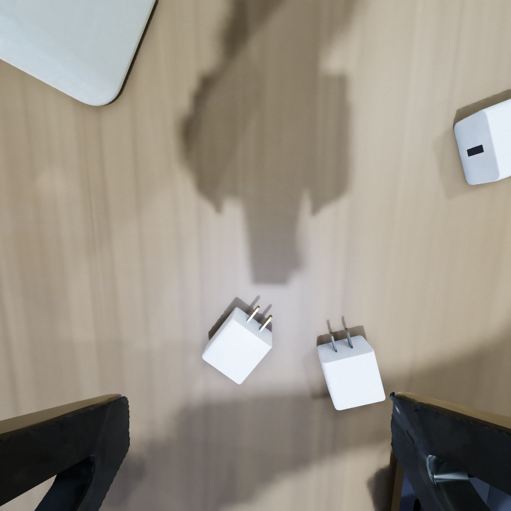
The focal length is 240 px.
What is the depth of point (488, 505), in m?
0.208
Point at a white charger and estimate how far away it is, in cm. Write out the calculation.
Position in the image: (358, 377)
Edge pixels: (324, 374), (376, 361)
Apparent size = √((376 - 324)² + (374 - 361)²) = 54 px
Physical size ≈ 4.0 cm
Depth = focal length × physical size / apparent size = 240 × 4.0 / 54 = 17.8 cm
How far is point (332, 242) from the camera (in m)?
0.192
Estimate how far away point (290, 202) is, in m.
0.189
